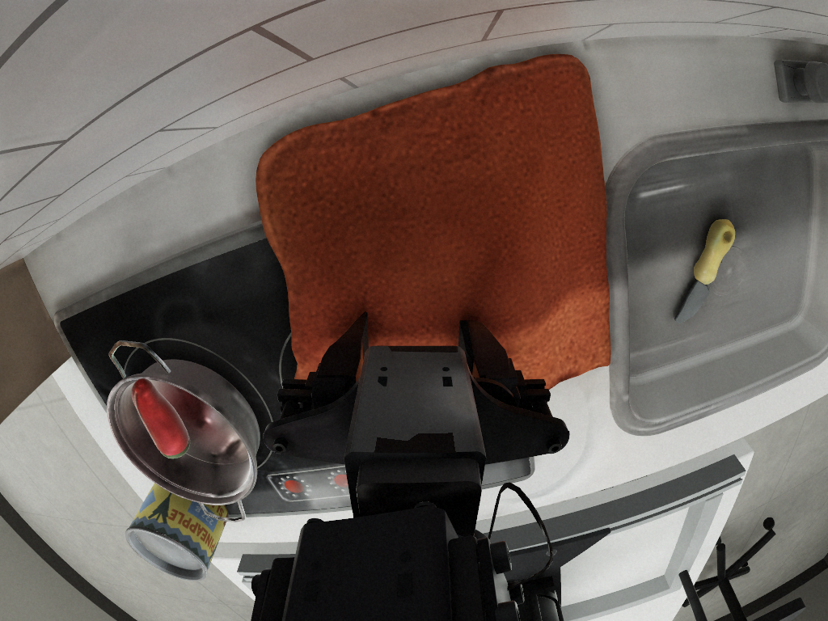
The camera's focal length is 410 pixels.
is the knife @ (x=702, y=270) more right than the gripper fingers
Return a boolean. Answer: True
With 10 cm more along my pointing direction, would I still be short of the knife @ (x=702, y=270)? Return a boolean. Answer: False
